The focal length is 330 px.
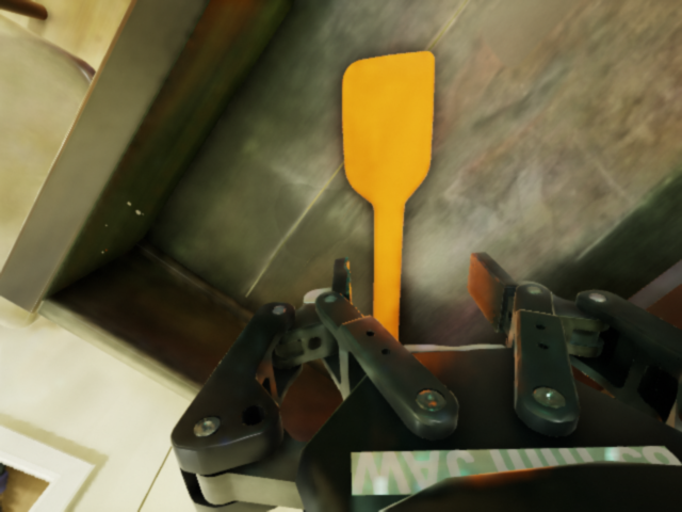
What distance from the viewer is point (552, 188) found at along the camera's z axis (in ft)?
0.745

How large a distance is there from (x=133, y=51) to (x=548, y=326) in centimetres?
17.3

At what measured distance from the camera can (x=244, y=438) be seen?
0.071m

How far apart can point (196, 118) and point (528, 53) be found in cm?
19.7

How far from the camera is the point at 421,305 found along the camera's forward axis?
263 millimetres

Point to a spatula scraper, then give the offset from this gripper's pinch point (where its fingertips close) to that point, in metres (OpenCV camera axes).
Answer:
[394, 161], offset (0.000, -0.067, 0.041)

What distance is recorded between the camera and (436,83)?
20.5 cm

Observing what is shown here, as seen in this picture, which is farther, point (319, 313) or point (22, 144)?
point (22, 144)

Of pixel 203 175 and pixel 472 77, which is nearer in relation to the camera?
pixel 472 77

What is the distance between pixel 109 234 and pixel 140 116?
0.270ft

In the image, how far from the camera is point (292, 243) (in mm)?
246

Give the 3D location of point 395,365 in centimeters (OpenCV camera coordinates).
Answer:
(1.4, 2.7, 8.2)

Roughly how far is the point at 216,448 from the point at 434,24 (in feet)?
0.753

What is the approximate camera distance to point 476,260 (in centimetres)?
15.4

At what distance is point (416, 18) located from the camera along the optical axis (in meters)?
0.193

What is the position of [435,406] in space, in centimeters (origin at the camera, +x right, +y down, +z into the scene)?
(2.0, 3.2, 7.0)

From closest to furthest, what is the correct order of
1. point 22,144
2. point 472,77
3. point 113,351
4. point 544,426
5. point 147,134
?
point 544,426 < point 147,134 < point 113,351 < point 472,77 < point 22,144

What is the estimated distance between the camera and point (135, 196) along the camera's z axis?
0.601 ft
